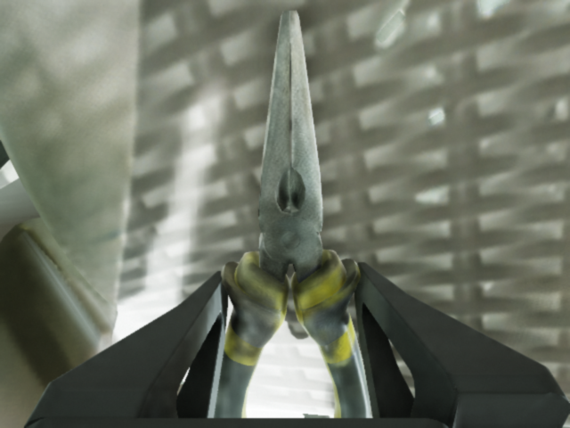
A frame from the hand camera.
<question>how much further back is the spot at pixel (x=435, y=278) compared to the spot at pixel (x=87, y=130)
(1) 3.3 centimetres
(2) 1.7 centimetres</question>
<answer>(1)</answer>
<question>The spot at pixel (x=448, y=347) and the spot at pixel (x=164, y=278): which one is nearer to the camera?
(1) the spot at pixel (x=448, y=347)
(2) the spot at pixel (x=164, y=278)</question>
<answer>(1)</answer>
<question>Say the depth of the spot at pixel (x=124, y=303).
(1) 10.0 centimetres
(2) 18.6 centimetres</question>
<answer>(2)</answer>
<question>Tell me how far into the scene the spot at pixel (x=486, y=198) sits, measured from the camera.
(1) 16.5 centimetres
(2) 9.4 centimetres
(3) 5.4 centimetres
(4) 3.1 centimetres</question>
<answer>(1)</answer>
